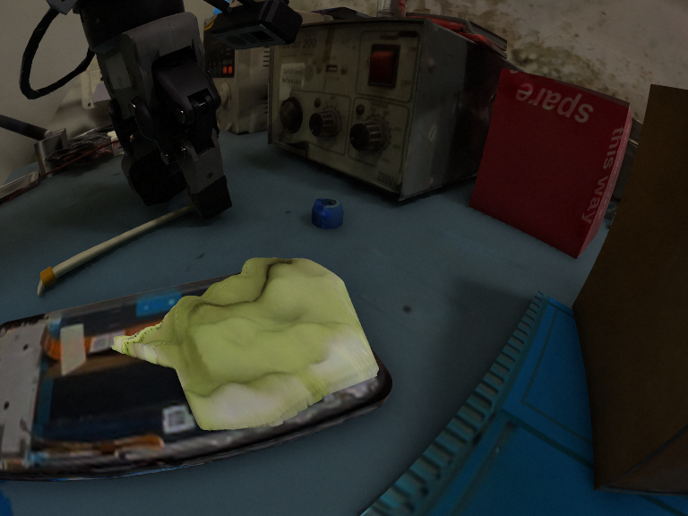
The direct distance between the crumpled yellow-green cloth @ (x=308, y=338) and the blue cap @ (x=322, y=209) works out to 107 mm.
The camera sees the blue cap @ (x=322, y=209) at a depth of 188 mm.
Of the red carton @ (x=562, y=125) and the crumpled yellow-green cloth @ (x=308, y=338), the one nearer the lens is the crumpled yellow-green cloth.
The distance from the red carton @ (x=562, y=125) to the surface at (x=566, y=391) is 175 mm.
In terms of distance to the camera, between the surface at (x=415, y=510) and the surface at (x=343, y=83) the larger belongs to the surface at (x=343, y=83).
Comparing how far the surface at (x=245, y=458) and the surface at (x=67, y=219) are from the camera, the nearer is the surface at (x=245, y=458).
